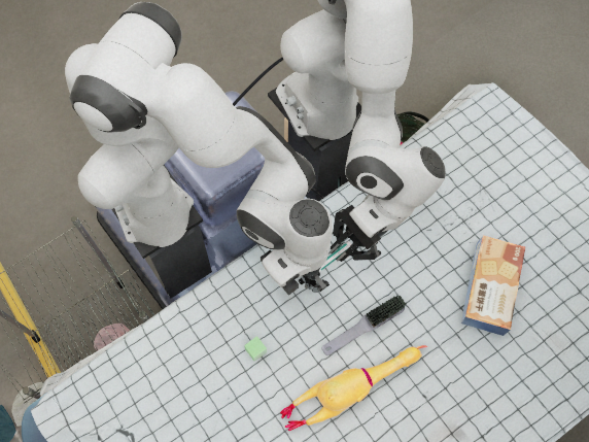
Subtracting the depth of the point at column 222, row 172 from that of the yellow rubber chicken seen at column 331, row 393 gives -0.23 m.
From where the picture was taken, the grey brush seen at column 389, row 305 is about 1.56 m away.
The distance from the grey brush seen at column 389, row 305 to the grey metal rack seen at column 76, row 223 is 0.85 m.
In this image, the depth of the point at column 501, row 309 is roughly 1.55 m.
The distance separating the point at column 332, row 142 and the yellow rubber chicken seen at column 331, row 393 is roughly 0.63 m.
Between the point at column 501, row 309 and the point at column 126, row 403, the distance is 0.84 m.
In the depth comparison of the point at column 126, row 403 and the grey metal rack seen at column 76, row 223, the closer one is the point at column 126, row 403.
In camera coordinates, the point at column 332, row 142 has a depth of 1.76 m.
